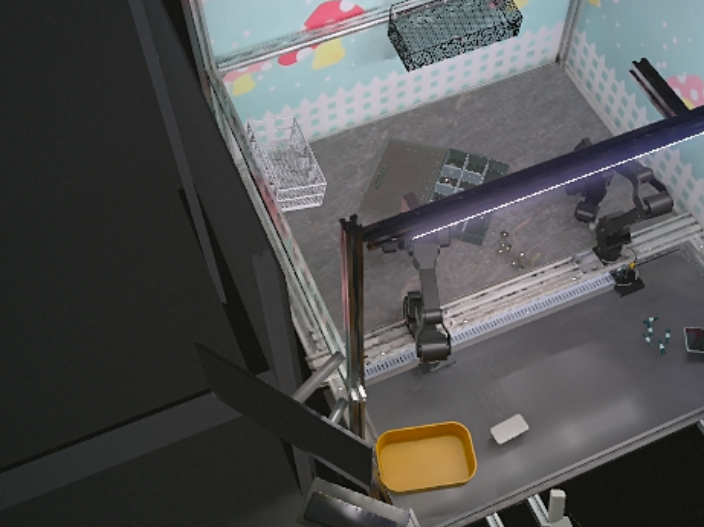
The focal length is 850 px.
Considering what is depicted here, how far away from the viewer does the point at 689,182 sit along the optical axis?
2.52 metres

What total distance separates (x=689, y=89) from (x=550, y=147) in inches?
18.95

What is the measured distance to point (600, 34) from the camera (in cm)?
270.0

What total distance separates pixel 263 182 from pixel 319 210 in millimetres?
478

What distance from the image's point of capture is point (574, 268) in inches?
97.51

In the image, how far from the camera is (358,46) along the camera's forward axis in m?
2.56

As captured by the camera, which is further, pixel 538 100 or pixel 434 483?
pixel 538 100

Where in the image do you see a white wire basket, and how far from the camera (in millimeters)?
(304, 150), 2254 millimeters

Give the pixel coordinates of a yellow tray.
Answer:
(406,454)

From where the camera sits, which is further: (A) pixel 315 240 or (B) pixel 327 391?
(A) pixel 315 240

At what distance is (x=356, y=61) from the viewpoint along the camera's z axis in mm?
2603

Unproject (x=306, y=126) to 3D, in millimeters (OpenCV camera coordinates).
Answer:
(-146, -440, 2737)

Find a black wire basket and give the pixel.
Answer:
(512, 28)

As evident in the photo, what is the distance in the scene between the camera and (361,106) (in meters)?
2.77

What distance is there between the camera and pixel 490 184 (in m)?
1.38

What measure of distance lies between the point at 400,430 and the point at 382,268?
0.53 metres

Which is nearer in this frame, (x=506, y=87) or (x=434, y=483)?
(x=434, y=483)

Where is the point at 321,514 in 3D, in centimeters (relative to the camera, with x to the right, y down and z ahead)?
(-6.1, 50.1, 171.0)

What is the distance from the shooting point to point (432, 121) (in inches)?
109.56

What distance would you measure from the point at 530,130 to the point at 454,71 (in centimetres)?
32.0
